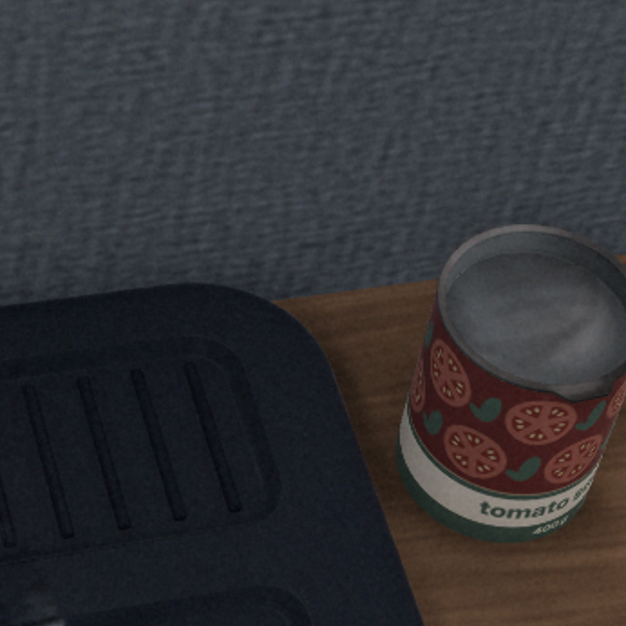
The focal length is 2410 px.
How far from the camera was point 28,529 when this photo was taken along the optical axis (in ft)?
2.175

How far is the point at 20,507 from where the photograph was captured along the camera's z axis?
66.7cm

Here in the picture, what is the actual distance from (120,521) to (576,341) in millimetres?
144

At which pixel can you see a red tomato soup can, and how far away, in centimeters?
[523,469], 70.5 centimeters

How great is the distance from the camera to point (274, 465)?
2.245 ft

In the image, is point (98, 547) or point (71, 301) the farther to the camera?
point (71, 301)

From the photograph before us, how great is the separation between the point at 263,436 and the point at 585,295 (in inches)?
4.16

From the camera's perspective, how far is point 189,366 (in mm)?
705

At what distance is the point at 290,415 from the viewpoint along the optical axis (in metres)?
0.696

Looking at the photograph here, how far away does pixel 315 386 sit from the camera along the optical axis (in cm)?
70.4

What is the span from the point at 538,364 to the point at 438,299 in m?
0.034

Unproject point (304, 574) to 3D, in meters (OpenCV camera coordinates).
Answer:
(-0.002, 0.072, 0.661)

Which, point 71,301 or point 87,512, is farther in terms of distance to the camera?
point 71,301

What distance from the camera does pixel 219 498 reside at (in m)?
0.678

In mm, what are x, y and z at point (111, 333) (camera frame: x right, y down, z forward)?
(-59, 6, 706)

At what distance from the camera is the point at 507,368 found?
69.1cm

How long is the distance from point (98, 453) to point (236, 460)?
0.039 m
